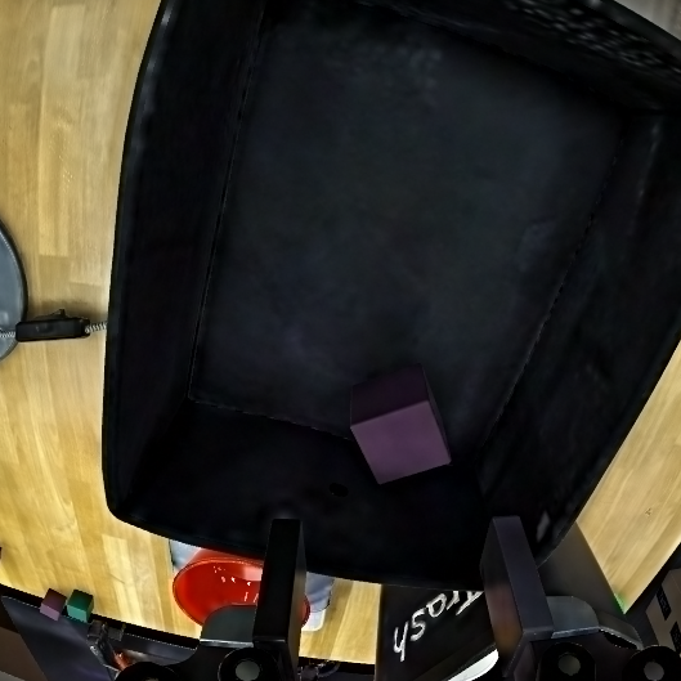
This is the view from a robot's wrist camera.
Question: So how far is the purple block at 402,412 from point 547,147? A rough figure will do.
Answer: 9 centimeters

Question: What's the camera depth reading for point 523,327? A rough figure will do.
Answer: 17 centimeters

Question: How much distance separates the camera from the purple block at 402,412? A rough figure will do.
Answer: 15 centimeters

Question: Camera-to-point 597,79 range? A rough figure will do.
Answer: 12 centimeters

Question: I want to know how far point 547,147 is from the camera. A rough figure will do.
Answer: 14 centimeters

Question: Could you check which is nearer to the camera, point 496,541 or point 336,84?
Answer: point 496,541

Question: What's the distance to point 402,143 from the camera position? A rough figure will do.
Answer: 14 centimeters

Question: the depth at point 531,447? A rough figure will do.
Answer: 16 centimeters

